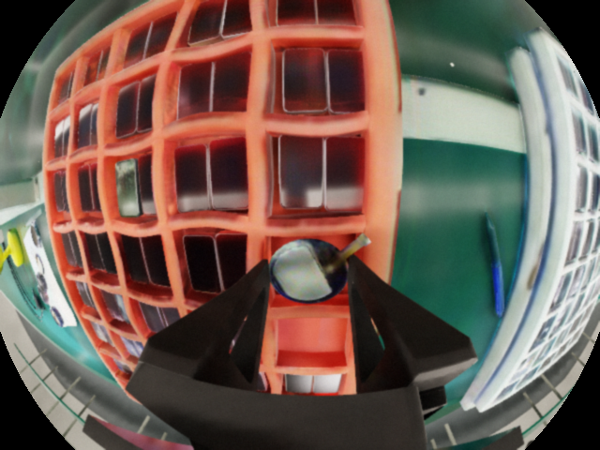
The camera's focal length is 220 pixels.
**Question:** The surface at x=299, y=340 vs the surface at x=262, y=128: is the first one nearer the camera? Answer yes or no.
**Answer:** no

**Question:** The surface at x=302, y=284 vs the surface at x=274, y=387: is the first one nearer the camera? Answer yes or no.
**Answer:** yes

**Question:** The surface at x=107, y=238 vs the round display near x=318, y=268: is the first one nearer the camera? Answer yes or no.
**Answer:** no

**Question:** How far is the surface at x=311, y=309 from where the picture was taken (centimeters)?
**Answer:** 13 cm

